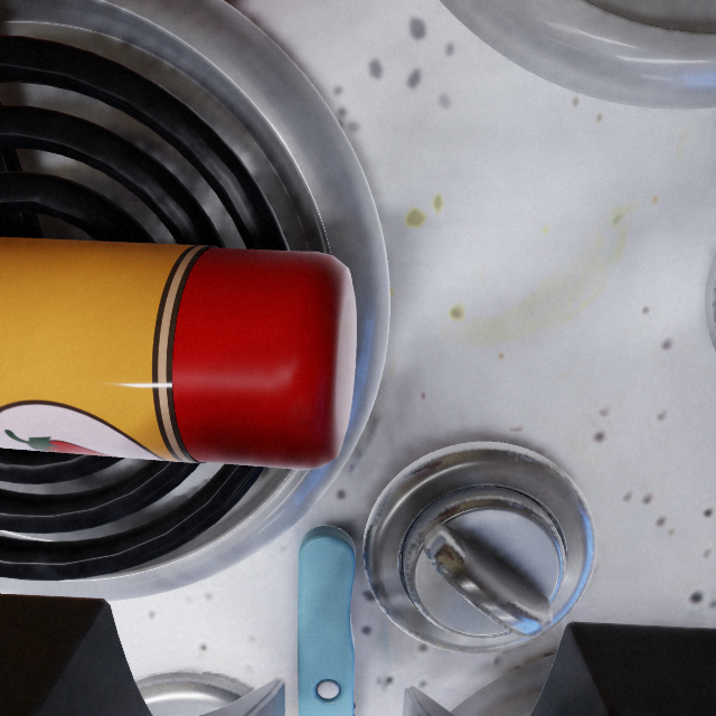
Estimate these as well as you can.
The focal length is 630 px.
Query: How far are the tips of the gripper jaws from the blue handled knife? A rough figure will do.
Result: 1 cm away.
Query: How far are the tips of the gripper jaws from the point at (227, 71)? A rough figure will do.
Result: 14 cm away.
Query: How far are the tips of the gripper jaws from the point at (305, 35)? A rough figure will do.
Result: 15 cm away.
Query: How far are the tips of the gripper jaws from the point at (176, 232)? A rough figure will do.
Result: 11 cm away.
